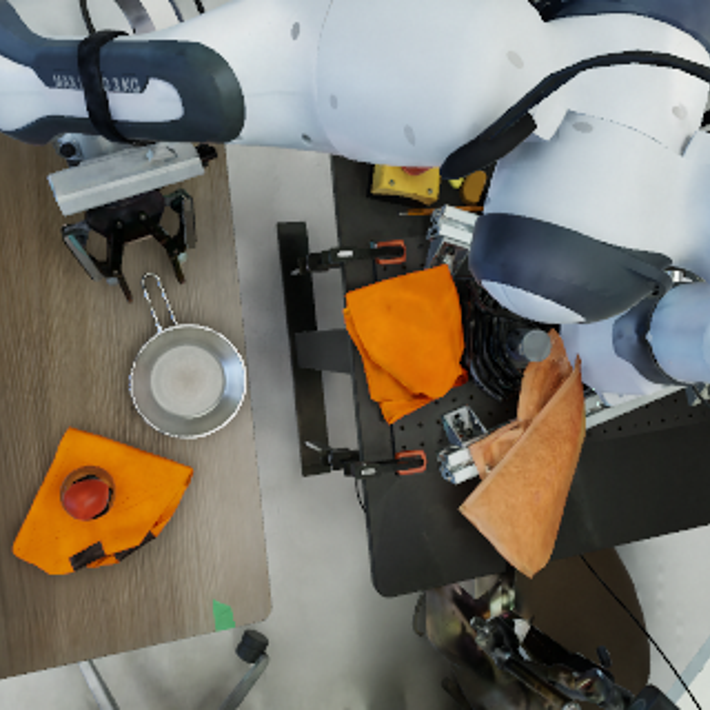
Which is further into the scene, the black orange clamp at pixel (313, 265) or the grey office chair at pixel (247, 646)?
The grey office chair.
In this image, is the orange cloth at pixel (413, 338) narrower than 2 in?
No.
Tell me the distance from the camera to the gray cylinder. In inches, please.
About 30.7 in.
